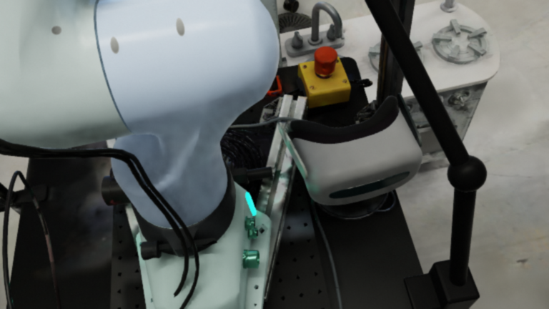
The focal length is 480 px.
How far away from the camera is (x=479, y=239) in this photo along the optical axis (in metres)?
1.43

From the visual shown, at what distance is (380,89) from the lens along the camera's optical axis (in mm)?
755

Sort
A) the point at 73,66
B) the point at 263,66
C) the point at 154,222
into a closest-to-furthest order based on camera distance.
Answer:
the point at 73,66
the point at 263,66
the point at 154,222

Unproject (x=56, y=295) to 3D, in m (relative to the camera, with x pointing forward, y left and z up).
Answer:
(0.645, 0.290, -0.188)

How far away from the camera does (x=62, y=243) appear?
75.3 cm

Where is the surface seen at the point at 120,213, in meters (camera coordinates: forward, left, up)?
(0.762, 0.242, -0.093)

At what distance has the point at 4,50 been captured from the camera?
32.7 cm

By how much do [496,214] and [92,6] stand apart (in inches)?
55.37

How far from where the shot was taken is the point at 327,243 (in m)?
0.71

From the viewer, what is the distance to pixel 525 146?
1587 millimetres

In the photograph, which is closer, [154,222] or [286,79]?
[154,222]

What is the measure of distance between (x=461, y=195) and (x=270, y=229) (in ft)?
0.86

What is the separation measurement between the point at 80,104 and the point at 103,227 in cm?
46.1

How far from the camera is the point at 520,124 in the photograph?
1.63 meters

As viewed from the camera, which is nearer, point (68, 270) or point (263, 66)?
point (263, 66)

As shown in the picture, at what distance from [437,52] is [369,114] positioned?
1.772 feet

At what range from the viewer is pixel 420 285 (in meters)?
0.66

